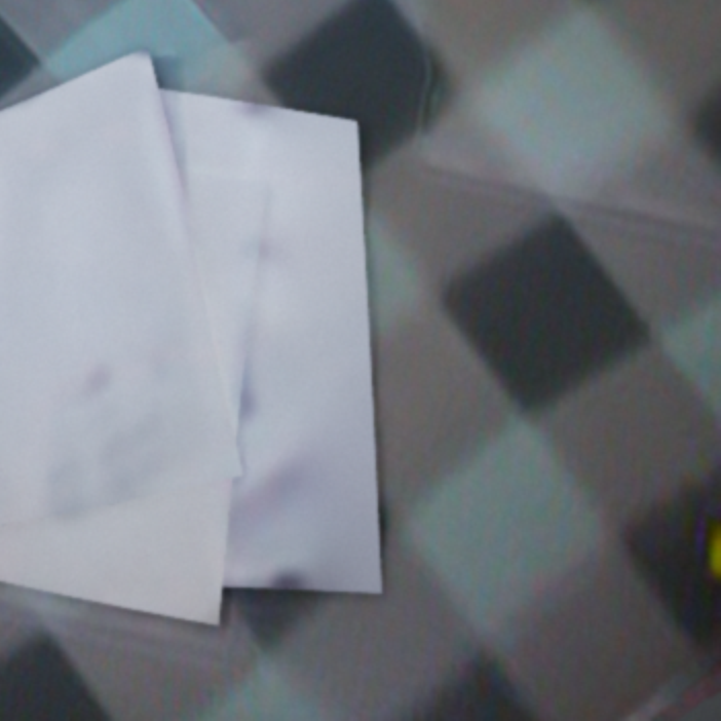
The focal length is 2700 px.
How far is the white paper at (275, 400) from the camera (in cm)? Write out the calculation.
Actual span ≈ 32.9 cm
Edge pixels: (258, 105), (286, 589)
Span in the image = √((286 − 258)² + (589 − 105)²) = 485 px
Distance = focal length × actual span / span in the image = 2700 × 32.9 / 485 = 183.2 cm
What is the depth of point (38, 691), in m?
1.785
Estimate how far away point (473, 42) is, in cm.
185.3
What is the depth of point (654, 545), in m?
1.771
